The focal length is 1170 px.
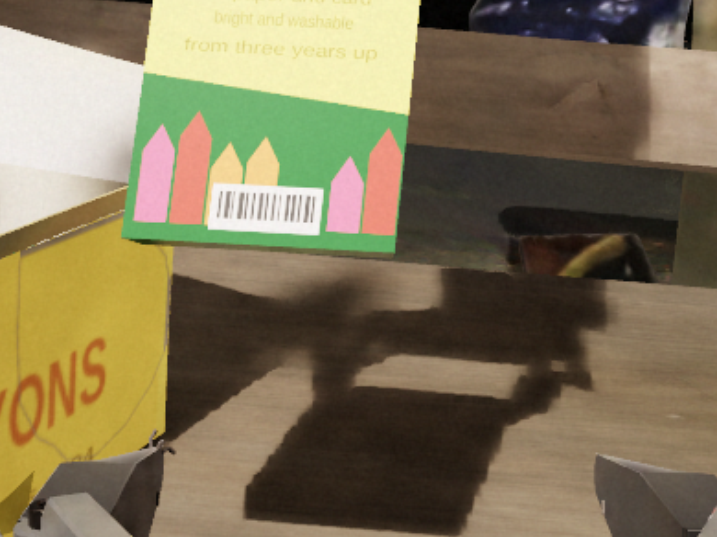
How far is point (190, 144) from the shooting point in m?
0.291

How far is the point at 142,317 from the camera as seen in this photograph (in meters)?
0.425

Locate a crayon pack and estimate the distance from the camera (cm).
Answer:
(269, 50), 29.3 cm

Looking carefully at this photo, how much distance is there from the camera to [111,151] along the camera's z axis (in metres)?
0.451

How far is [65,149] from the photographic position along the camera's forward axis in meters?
0.454

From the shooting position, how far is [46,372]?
37.4 centimetres

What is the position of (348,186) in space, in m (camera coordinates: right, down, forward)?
(-0.003, -0.020, 0.289)

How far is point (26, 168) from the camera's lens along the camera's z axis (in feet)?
1.465

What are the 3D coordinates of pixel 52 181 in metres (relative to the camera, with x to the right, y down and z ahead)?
(-0.118, -0.034, 0.444)

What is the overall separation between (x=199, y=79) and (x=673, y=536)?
0.172 metres

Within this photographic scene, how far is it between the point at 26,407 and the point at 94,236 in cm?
5.9

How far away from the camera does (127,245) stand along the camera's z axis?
40.4 centimetres

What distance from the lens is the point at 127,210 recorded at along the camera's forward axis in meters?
0.289
